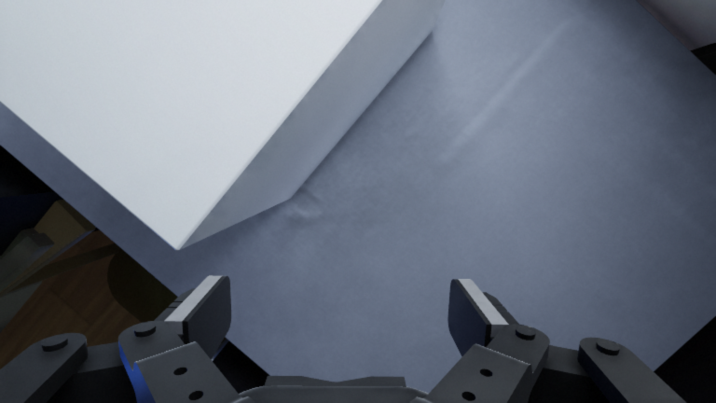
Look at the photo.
What's the distance to pixel [19, 190] from the camera position? (in cm)
Answer: 52.9
What's the distance to pixel [9, 184] from the camera position? (in cm)
Answer: 52.6
What's the distance to pixel [472, 104] from the camera position? (in cm)
Answer: 41.5
